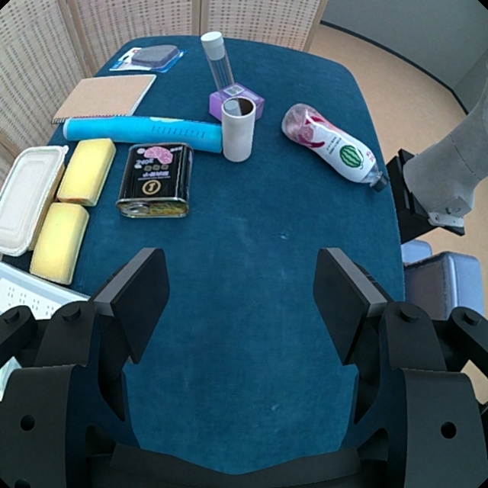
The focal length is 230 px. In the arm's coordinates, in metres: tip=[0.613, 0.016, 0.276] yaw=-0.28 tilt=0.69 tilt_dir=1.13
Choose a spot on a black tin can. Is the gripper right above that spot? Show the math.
Black tin can: pixel (146, 196)
Where the gripper would land: (221, 303)
Gap right in the picture ≈ -0.096 m
Gap up in the picture ≈ 0.121 m
Picture right, in the arm's axes = (cos(yaw), sin(yaw)) = (cos(-0.28), sin(-0.28)) = (0.961, -0.276)
Picture up, in the arm's axes = (-sin(yaw), cos(yaw)) = (0.276, 0.961)
Move = gap right × picture right + gap up × picture up = -0.096 × (0.961, -0.276) + 0.121 × (0.276, 0.961) = (-0.059, 0.143) m
Goal = tip + move = (0.613, 0.016) + (-0.059, 0.143) = (0.554, 0.159) m
Distance to move = √((-0.059)² + 0.143²) = 0.155 m
Lined up (within 0.02 m)? 0.155 ≥ 0.02, so no
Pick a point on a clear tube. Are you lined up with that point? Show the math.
Clear tube: pixel (219, 64)
Where the gripper would land: (221, 303)
Gap right in the picture ≈ -0.017 m
Gap up in the picture ≈ 0.217 m
Picture right, in the arm's axes = (cos(yaw), sin(yaw)) = (cos(-0.28), sin(-0.28)) = (0.961, -0.276)
Picture up, in the arm's axes = (-sin(yaw), cos(yaw)) = (0.276, 0.961)
Move = gap right × picture right + gap up × picture up = -0.017 × (0.961, -0.276) + 0.217 × (0.276, 0.961) = (0.044, 0.213) m
Goal = tip + move = (0.613, 0.016) + (0.044, 0.213) = (0.657, 0.229) m
Distance to move = √(0.044² + 0.213²) = 0.217 m
Lined up (within 0.02 m)? 0.217 ≥ 0.02, so no
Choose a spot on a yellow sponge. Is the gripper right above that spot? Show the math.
Yellow sponge: pixel (49, 258)
Where the gripper would land: (221, 303)
Gap right in the picture ≈ -0.237 m
Gap up in the picture ≈ 0.038 m
Picture right, in the arm's axes = (cos(yaw), sin(yaw)) = (cos(-0.28), sin(-0.28)) = (0.961, -0.276)
Picture up, in the arm's axes = (-sin(yaw), cos(yaw)) = (0.276, 0.961)
Move = gap right × picture right + gap up × picture up = -0.237 × (0.961, -0.276) + 0.038 × (0.276, 0.961) = (-0.217, 0.102) m
Goal = tip + move = (0.613, 0.016) + (-0.217, 0.102) = (0.396, 0.118) m
Distance to move = √((-0.217)² + 0.102²) = 0.240 m
Lined up (within 0.02 m)? 0.240 ≥ 0.02, so no
